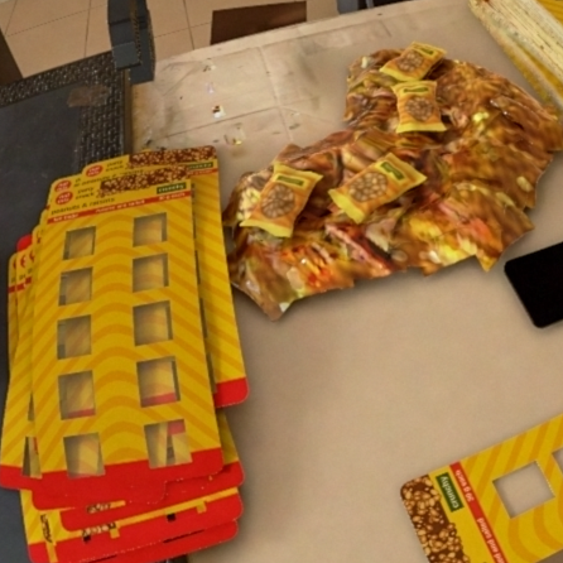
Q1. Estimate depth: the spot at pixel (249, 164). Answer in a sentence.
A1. I'd say 0.652 meters.

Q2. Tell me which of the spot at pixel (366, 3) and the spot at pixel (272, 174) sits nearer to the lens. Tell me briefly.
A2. The spot at pixel (272, 174), it seems.

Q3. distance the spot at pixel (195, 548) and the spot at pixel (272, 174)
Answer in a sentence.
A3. My estimate is 0.361 meters.

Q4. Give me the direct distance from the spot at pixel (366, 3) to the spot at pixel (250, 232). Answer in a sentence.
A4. It's about 1.557 meters.

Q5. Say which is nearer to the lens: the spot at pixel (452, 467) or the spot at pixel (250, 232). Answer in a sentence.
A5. The closer one is the spot at pixel (452, 467).

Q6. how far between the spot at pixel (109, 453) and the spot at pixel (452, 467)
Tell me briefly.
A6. ~0.274 meters

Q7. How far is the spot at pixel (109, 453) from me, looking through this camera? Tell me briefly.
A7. Somewhere near 0.454 meters.

